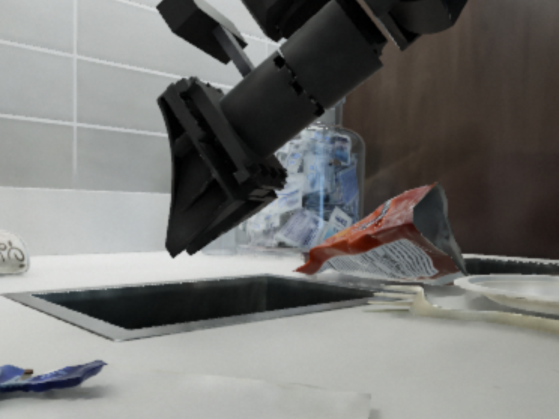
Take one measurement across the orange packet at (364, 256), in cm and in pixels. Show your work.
Physical span ~ 14.9 cm
Edges: (305, 274), (453, 231)
Apparent span = sqrt((453 - 305)**2 + (274 - 231)**2) = 154 px
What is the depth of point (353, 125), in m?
1.175
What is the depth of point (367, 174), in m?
1.151
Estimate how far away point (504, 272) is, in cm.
83.6
